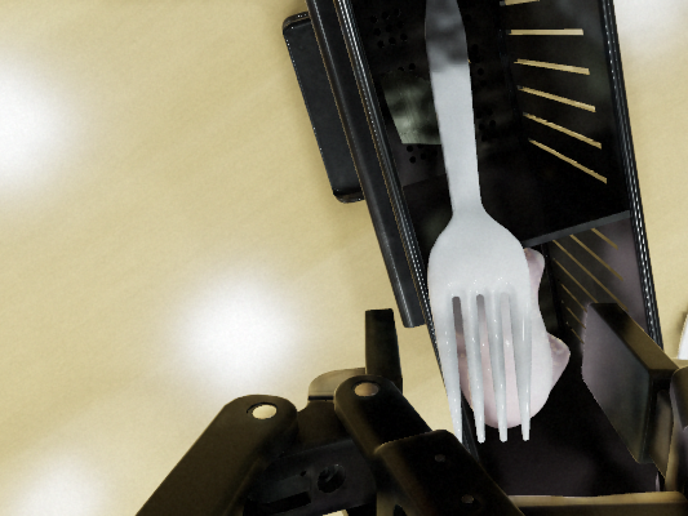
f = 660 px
How far does the white fork at (x=467, y=261) sit from the spot at pixel (x=567, y=379)? In m, please. Approximately 0.123 m
Check whether the distance from the camera to the spot at pixel (x=567, y=379) is below 0.2 m. Reply YES or NO. NO
distance from camera to the spot at pixel (x=474, y=279)? In m, please. Approximately 0.165 m
depth of the spot at pixel (x=192, y=41)
In m, please. Approximately 0.260 m
Please report the distance between the lens and the white fork at (x=467, y=261). In m, please. Approximately 0.166 m
Guess how far the spot at pixel (x=394, y=356) is from the lens. In m, please. Approximately 0.138 m
Determine whether the spot at pixel (x=516, y=102) or the spot at pixel (x=407, y=453) is closer to the camera. The spot at pixel (x=407, y=453)
